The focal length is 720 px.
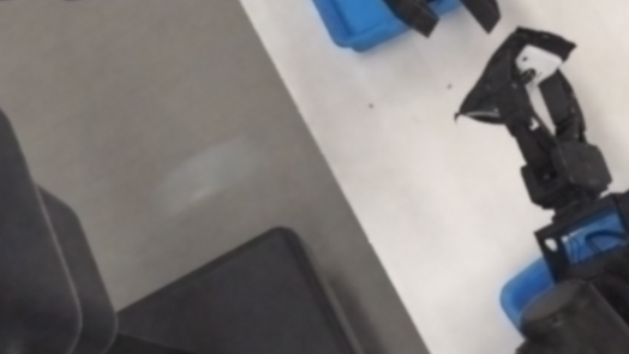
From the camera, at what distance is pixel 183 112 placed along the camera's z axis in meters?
2.039

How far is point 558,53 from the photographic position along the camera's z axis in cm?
76.5

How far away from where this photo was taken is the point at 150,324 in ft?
5.109

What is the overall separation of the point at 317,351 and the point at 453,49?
27.29 inches

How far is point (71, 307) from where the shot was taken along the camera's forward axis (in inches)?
21.86

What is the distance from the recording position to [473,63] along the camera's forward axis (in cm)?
104.2

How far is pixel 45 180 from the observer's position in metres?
2.078

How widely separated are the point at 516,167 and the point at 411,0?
0.310 metres

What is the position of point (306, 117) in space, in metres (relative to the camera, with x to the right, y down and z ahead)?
(-0.008, -0.085, 1.081)

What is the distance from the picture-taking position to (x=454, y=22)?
1.072 m

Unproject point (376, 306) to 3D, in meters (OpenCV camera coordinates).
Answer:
(0.152, 0.314, 1.717)

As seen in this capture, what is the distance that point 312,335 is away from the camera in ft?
4.802

